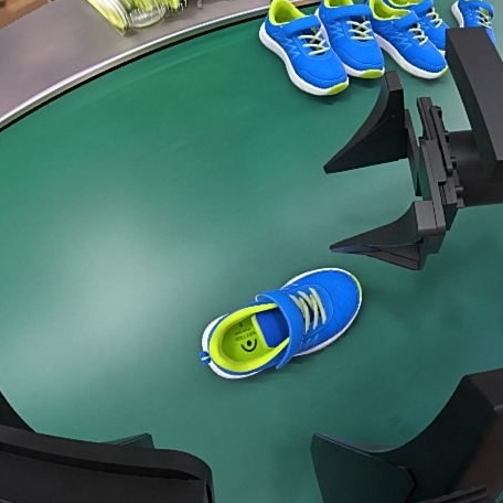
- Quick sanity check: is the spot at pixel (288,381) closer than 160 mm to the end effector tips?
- no
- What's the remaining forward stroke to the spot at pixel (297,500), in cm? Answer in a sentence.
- The approach depth from the fingertips to the spot at pixel (297,500) is about 9.6 cm.
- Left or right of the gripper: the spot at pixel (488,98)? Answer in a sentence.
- The lateral correction needed for the spot at pixel (488,98) is to the right.
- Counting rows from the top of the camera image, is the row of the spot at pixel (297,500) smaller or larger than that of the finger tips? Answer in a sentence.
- The row number is larger for the spot at pixel (297,500).
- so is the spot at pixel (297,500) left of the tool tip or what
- no
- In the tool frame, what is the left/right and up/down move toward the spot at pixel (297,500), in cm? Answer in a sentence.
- The sideways and vertical offset from the gripper's axis to the spot at pixel (297,500) is 6.6 cm right and 22.3 cm down.
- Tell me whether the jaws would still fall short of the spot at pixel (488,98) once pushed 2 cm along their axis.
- yes
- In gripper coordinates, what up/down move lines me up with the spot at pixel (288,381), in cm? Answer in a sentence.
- For the arm to point straight at the spot at pixel (288,381), its up/down shift in the tool frame is 11.0 cm down.
